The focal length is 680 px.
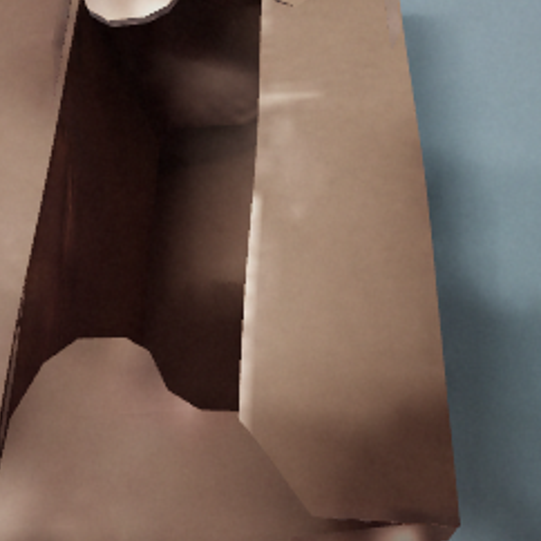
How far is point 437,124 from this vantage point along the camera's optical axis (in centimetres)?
37.1

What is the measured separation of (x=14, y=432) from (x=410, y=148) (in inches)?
5.23

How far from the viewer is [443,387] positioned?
176mm

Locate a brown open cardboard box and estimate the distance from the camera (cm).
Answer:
(188,251), 34.0 cm

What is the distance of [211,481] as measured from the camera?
171mm

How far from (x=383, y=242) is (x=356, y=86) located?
0.055 meters

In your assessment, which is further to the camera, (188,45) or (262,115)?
(188,45)

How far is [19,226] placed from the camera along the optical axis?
0.642 ft

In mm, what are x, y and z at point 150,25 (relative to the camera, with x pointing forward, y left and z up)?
(287, 52, 107)

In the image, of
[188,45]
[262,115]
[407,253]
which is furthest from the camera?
[188,45]

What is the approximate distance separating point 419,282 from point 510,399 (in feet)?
0.524

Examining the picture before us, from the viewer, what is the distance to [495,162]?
361mm

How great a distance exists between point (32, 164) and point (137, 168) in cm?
11.3

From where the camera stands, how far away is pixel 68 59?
0.218 meters

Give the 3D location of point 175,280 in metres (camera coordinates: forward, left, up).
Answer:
(0.335, 0.046, -0.003)

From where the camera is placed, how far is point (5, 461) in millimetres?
175

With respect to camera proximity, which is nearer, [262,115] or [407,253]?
[407,253]

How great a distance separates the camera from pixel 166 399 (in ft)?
0.592
